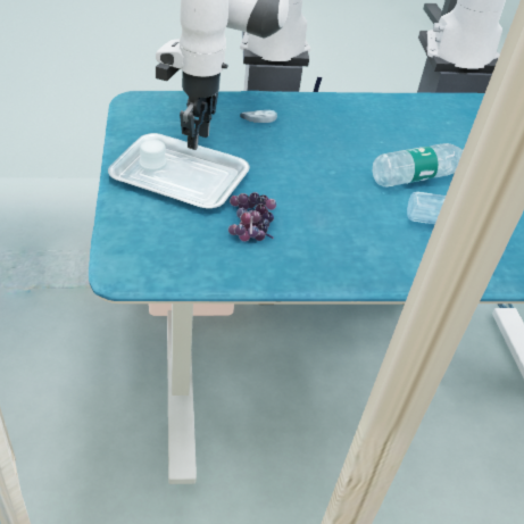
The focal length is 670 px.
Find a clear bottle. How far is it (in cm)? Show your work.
Pixel: (447, 154)
Edges: (415, 148), (421, 180)
Apparent span = sqrt((421 - 415)^2 + (180 - 148)^2) = 33 px
Real span: about 6.7 cm
Distance = focal length * real span / apparent span = 670 * 6.7 / 33 = 136.0 cm
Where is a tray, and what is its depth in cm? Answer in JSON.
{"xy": [201, 186], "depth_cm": 134.9}
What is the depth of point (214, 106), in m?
1.394
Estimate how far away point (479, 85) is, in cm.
175.9
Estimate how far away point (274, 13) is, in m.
1.218
